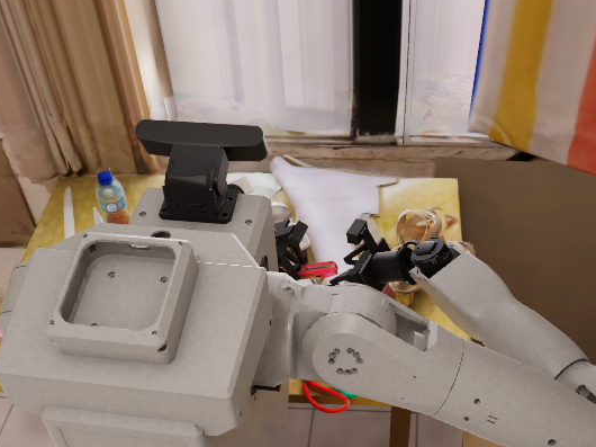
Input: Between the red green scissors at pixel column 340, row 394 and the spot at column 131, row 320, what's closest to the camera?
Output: the spot at column 131, row 320
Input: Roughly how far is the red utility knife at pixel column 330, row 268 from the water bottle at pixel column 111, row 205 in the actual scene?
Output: 0.6 m
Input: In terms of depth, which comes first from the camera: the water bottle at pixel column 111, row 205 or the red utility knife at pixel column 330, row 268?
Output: the red utility knife
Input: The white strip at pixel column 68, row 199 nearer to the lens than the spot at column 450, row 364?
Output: no
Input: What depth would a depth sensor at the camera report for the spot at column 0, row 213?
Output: 2.3 m
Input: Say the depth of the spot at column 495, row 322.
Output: 1.2 m
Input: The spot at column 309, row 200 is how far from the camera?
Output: 2.0 m
